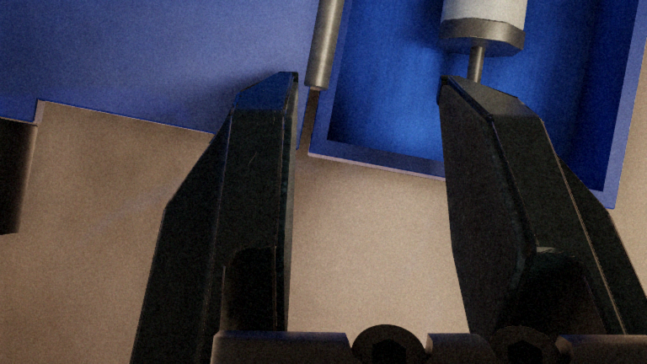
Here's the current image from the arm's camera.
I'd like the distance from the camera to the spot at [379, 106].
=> Looks like 155 mm.
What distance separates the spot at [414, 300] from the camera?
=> About 163 mm from the camera.
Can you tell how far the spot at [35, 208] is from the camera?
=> The spot at [35, 208] sits about 159 mm away.
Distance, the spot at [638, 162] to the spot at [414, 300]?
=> It's about 61 mm.
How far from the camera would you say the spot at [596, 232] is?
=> About 91 mm.
